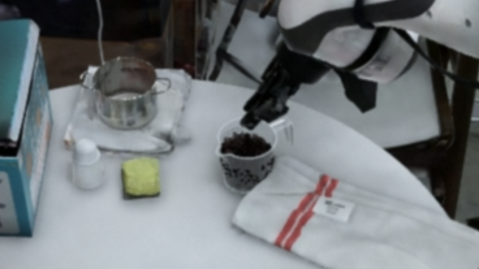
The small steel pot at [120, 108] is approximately 0.3 ft in width.
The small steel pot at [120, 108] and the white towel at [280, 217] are 1.0 ft apart.
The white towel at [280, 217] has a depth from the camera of 5.4 ft.
